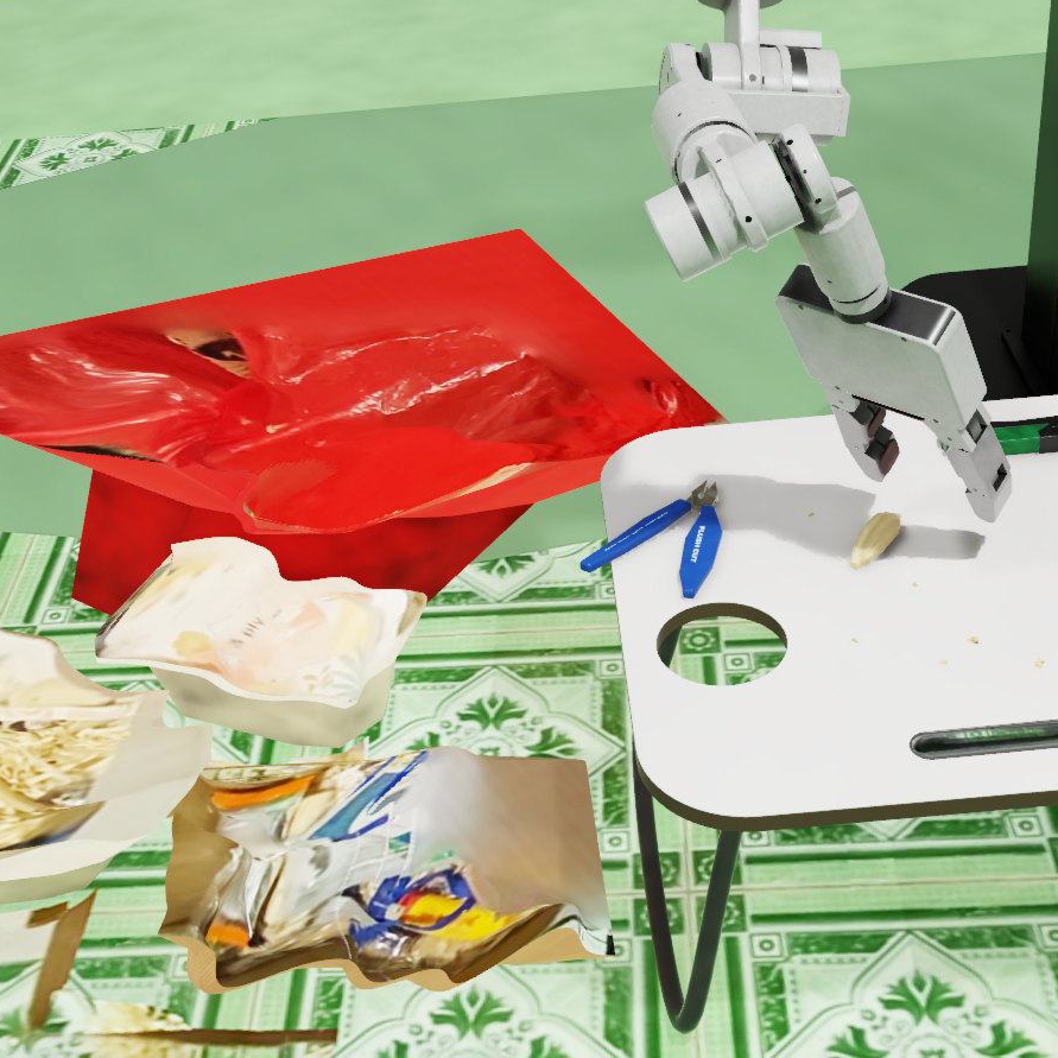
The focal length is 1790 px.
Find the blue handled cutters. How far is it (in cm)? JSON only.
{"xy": [708, 523], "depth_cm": 172.1}
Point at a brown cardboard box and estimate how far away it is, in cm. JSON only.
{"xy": [398, 887], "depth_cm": 179.2}
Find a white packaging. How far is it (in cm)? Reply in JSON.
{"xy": [301, 690], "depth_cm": 197.2}
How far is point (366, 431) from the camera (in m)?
2.037
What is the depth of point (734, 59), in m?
1.560
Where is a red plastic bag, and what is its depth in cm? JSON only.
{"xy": [311, 428], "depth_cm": 205.1}
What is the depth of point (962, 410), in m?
1.453
